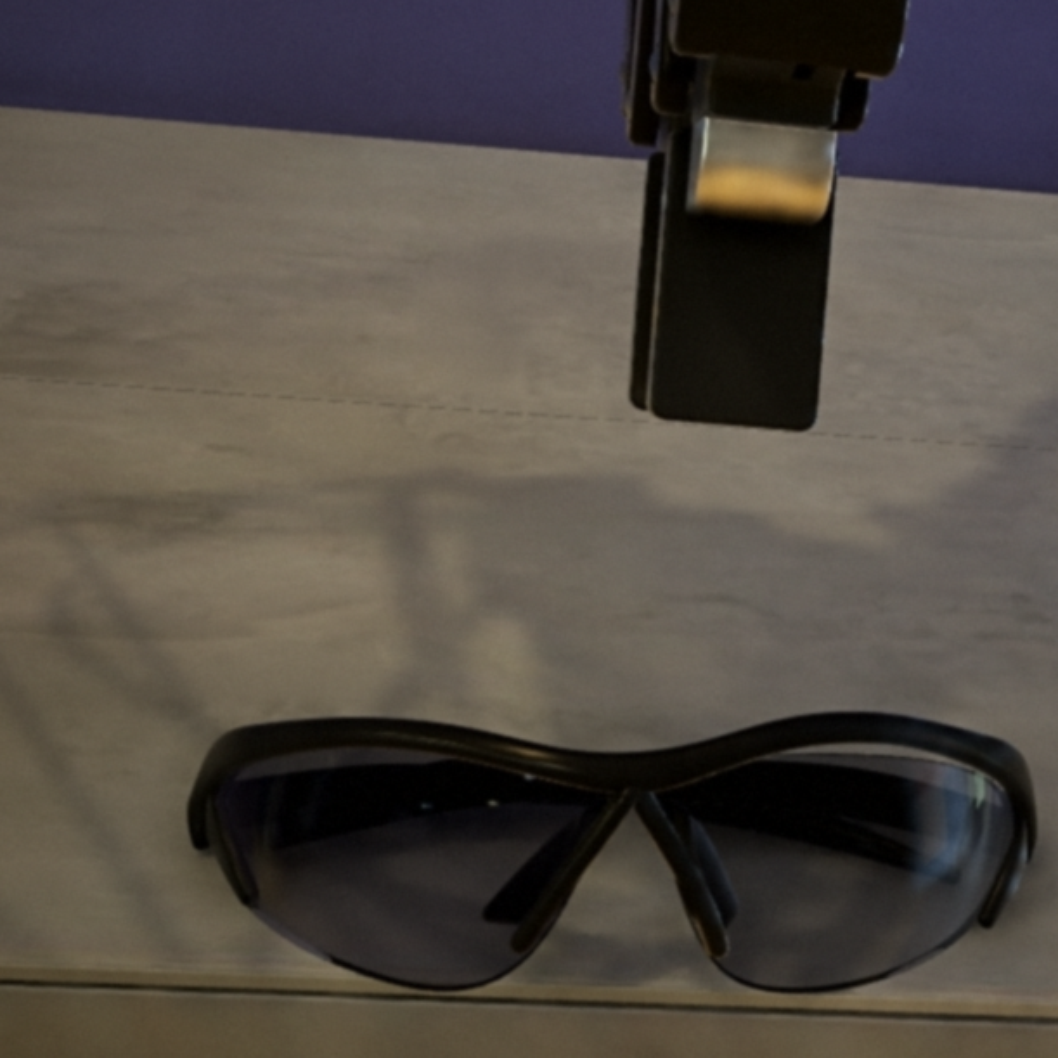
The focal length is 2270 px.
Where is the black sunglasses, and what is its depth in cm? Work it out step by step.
Pixel: (842, 873)
Endpoints: (216, 859), (1033, 850)
Size in the image = sqrt((1033 - 216)^2 + (859 - 850)^2) = 817 px
Actual size: about 13.0 cm
Depth = focal length * actual size / size in the image = 2270 * 13.0 / 817 = 36.1 cm
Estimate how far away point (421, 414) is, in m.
0.534
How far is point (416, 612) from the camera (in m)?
0.445
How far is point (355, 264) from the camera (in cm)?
62.4
